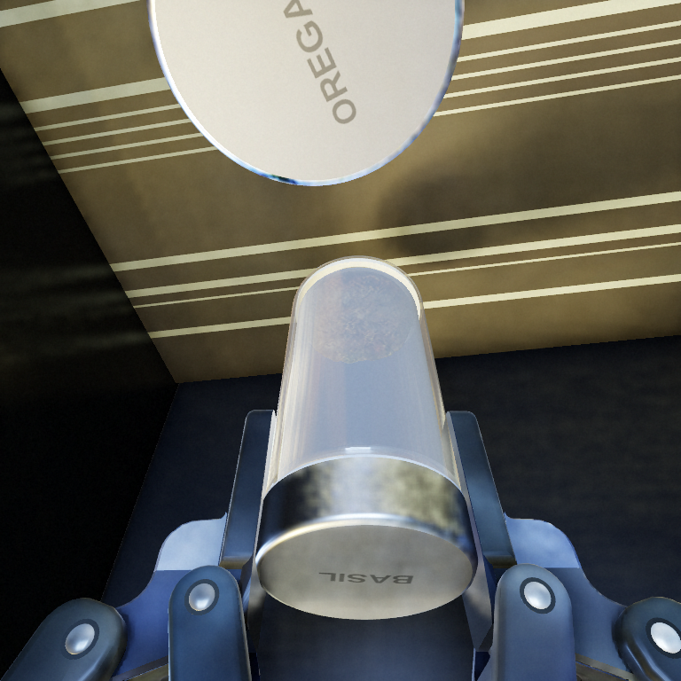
1. Give the depth of the spot at pixel (x=532, y=168) relative to the camera. [cm]
17.3
2. Any idea how far the spot at pixel (x=370, y=516) is from the spot at pixel (x=532, y=168), in cm?
14.4
3. Compare the spot at pixel (x=58, y=270) with the spot at pixel (x=272, y=675): which one is closer to the camera?
spot at pixel (x=272, y=675)
4. Is the distance from the camera to the spot at pixel (x=370, y=516) greater than the distance to the spot at pixel (x=629, y=237)? Reply YES or NO.
NO
5. How far does the camera sit from the spot at pixel (x=66, y=8), in cm?
14.3
6. Range to the spot at pixel (x=502, y=72), in cm?
15.2
7. Straight-line distance, the spot at pixel (x=502, y=72) to the spot at pixel (x=66, y=8), in cm?
13.4
